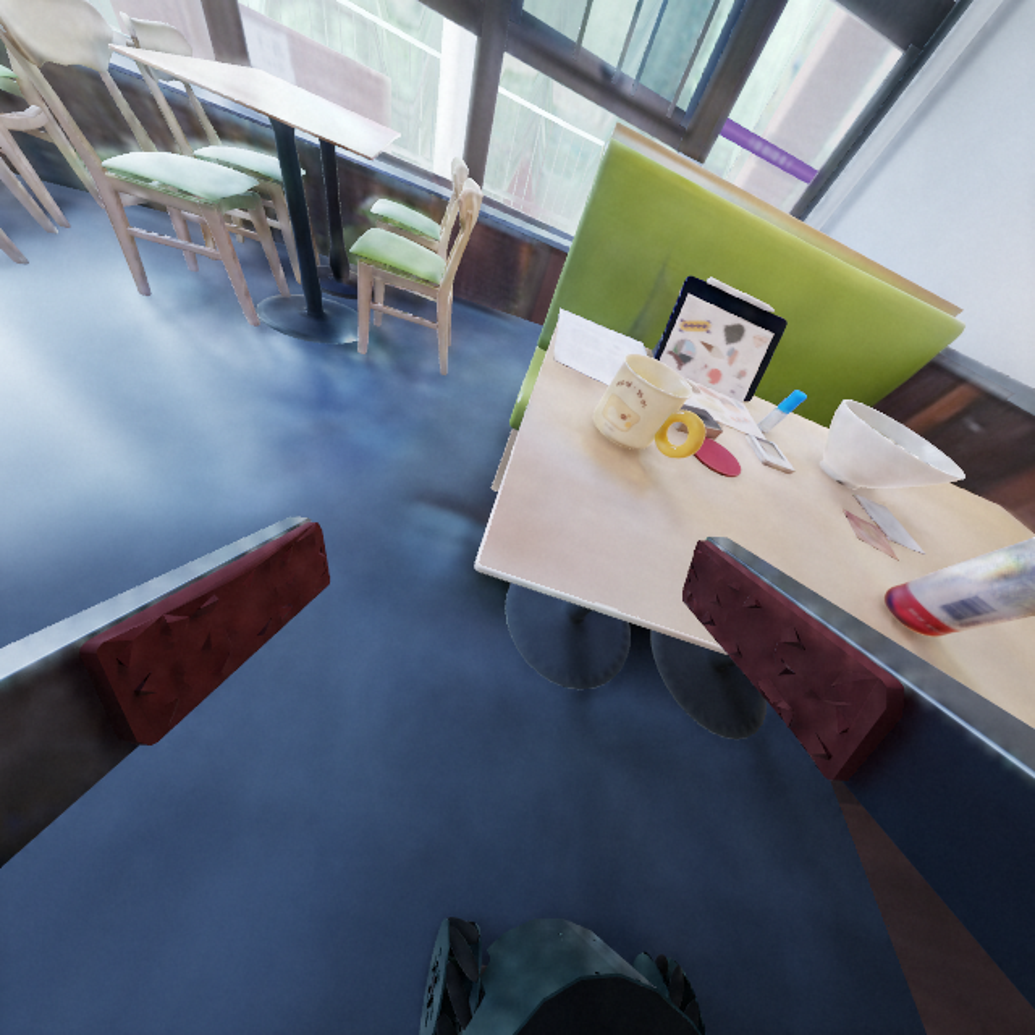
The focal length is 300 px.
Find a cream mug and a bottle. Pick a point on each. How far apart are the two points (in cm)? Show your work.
Cream mug: pixel (644, 421), depth ≈ 38.3 cm
Bottle: pixel (1009, 579), depth ≈ 29.7 cm
Difference across the image ≈ 36.9 cm
Depth difference = 38.3 - 29.7 = 8.6 cm
Straight-line distance = √(difference across the image² + depth difference²) = √(36.9² + 8.6²) = 37.9 cm
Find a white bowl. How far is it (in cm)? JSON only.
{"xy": [914, 463], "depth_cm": 47.5}
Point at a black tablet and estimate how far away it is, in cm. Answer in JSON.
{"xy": [741, 311], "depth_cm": 65.5}
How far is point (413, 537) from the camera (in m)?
1.08
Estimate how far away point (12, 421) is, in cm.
90.5
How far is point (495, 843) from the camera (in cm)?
68.3
